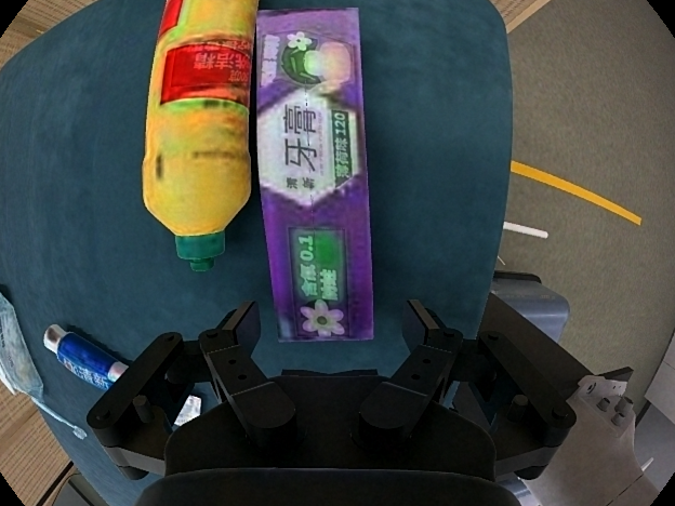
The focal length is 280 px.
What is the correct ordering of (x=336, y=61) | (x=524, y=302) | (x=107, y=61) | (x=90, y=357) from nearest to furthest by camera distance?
(x=336, y=61) → (x=107, y=61) → (x=90, y=357) → (x=524, y=302)

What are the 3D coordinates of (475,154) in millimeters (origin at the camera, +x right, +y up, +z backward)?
(92, 66, -160)

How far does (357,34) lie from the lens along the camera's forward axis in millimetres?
108

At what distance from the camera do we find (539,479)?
0.548 ft

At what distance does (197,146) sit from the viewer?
0.11 meters

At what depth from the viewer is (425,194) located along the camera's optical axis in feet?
0.55

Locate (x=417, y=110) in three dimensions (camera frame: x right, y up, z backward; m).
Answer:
(0.050, 0.090, -0.154)

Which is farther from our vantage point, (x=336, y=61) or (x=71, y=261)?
(x=71, y=261)

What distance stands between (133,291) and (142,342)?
0.05 m

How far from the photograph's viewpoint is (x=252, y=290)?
18.1cm

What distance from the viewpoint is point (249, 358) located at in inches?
3.07

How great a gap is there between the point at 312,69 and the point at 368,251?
95 mm

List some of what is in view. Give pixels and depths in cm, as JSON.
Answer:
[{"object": "yellow bottle", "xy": [195, 64], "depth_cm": 9.5}, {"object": "purple toothpaste box", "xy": [305, 190], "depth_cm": 12.7}]

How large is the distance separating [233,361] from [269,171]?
0.285 feet

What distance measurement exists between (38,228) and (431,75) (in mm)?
392

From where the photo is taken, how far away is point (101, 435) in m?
0.04

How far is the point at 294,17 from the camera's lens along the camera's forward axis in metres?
0.10

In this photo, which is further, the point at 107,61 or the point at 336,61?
the point at 107,61
